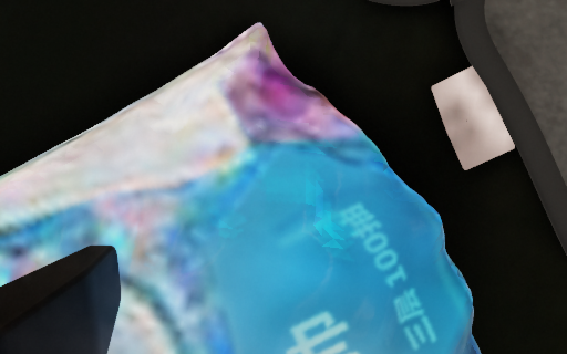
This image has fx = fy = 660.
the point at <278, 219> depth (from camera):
5.8 in
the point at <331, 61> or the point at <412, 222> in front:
The point at <412, 222>
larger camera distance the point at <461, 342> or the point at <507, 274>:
The point at <507, 274>
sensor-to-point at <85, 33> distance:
7.2 in
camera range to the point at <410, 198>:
6.1 in
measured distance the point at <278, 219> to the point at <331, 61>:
2.3 in
